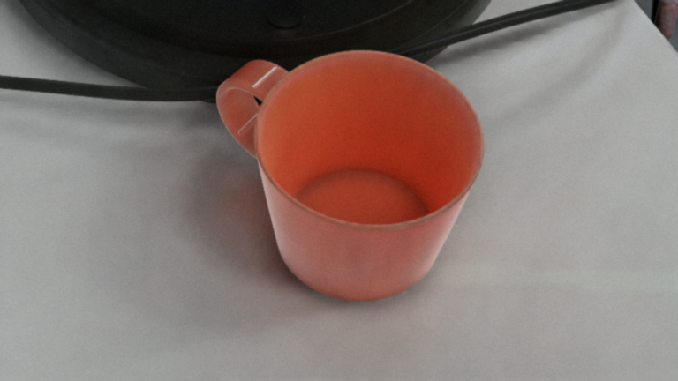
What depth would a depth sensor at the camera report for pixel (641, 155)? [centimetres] 57.0 cm or so.
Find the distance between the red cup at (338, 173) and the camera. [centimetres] Approximately 55.9 cm.
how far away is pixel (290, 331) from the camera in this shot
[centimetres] Roughly 52.8 cm from the viewpoint.
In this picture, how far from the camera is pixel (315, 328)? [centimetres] Approximately 52.9 cm.
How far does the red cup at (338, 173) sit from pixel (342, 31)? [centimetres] Around 4.1 cm, point to point.
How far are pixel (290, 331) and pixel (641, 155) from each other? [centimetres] Close to 11.6 cm.
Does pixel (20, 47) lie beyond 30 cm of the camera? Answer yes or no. yes
